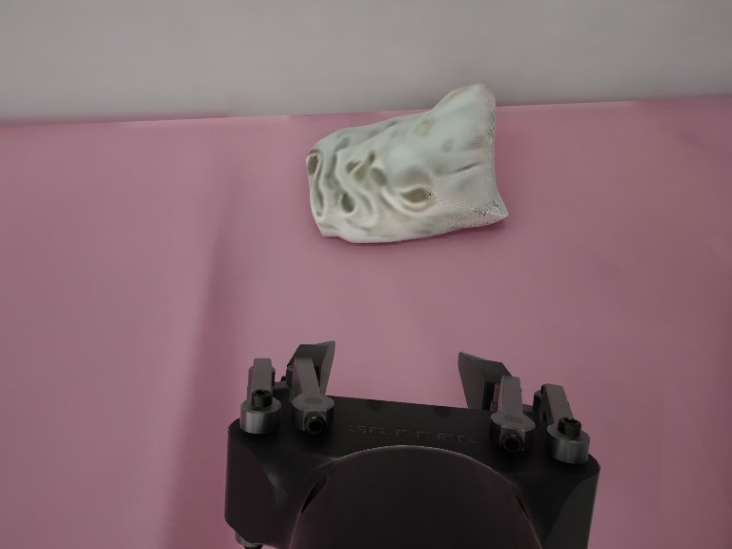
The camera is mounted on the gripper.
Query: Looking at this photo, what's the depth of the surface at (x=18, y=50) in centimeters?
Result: About 42.3 cm.
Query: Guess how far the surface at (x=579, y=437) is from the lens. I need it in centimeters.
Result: About 11.3 cm.
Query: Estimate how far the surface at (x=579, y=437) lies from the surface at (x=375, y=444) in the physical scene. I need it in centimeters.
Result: About 4.9 cm.
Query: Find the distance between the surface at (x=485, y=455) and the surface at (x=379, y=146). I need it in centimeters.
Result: About 31.9 cm.
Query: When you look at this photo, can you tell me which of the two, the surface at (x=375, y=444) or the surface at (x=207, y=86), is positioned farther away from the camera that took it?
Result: The surface at (x=207, y=86).
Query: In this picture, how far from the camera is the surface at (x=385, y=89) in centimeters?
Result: About 47.7 cm.
